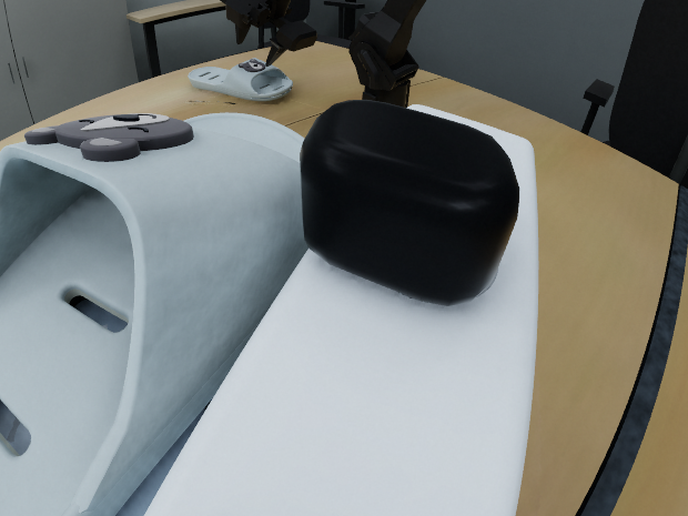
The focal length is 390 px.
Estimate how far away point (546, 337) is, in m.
0.291
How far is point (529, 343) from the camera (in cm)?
6.7
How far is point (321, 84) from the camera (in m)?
0.697
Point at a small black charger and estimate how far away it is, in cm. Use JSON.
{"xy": [415, 176], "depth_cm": 5.8}
